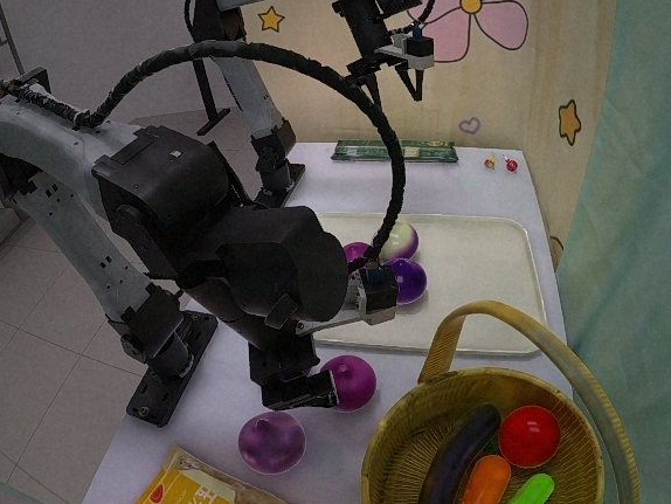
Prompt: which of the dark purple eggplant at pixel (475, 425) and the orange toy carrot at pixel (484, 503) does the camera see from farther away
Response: The dark purple eggplant.

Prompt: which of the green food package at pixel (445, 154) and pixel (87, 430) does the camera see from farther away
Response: Pixel (87, 430).

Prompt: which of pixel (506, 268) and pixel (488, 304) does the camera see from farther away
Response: Pixel (506, 268).

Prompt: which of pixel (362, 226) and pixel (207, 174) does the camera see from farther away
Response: Pixel (362, 226).

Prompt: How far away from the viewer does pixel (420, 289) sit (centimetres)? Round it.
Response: 56 centimetres.

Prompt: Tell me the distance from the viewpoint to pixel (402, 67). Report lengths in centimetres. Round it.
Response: 63 centimetres.

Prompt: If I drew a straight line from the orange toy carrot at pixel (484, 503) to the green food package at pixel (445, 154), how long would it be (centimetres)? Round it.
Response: 74 centimetres.

